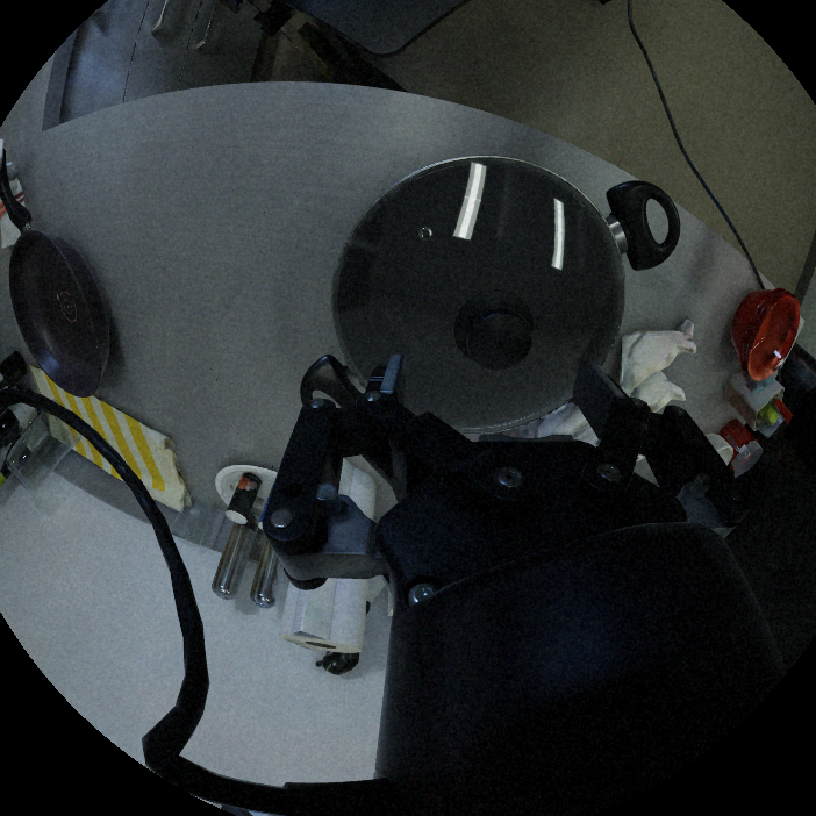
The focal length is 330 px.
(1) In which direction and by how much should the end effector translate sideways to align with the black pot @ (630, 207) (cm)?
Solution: Seen from the wrist camera, the black pot @ (630, 207) is offset from the fingertips by 12.7 centimeters right.
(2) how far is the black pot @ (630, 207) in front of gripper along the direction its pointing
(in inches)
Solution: Moving straight along its axis, the tool tip reaches the level of the black pot @ (630, 207) after 3.7 inches.
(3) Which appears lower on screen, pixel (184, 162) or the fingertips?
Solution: In the picture, the fingertips appear lower than pixel (184, 162).
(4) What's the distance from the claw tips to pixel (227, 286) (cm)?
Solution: Measured from the fingertips, pixel (227, 286) is 33.9 centimeters away.
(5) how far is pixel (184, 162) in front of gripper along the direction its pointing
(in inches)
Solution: Moving straight along its axis, the tool tip reaches the level of pixel (184, 162) after 6.9 inches.
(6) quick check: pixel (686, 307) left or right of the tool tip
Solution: To center on pixel (686, 307), the arm must translate right.
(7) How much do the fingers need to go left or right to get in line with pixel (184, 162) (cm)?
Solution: Relative to the jaws, the side-to-side position of pixel (184, 162) is 31.4 centimeters left.
